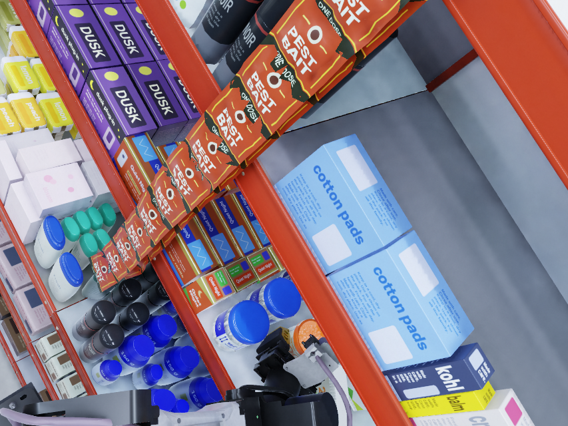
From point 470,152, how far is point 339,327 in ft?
1.69

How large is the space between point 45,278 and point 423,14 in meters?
0.92

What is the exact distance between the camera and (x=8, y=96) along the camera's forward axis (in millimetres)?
1015

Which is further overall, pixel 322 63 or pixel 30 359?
pixel 30 359

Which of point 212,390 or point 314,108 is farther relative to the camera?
point 212,390

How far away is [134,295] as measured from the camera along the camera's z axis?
913 mm

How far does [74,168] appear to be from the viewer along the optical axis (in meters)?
0.95

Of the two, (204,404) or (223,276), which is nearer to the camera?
(223,276)

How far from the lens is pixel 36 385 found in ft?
4.71

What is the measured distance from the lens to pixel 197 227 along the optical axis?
0.77 m

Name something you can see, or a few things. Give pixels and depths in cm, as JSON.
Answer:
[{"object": "white bottle", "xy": [45, 239], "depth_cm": 90.9}]

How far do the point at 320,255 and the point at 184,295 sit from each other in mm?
328

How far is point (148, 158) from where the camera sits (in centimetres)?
77.3

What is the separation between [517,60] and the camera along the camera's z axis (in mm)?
347

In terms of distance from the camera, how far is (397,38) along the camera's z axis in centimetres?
92.8

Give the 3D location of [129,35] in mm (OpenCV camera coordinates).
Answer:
(-280, -322, 850)

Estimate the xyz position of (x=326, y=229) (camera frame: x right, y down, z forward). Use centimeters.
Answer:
(4.7, 1.9, 53.1)

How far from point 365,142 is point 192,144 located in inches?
11.01
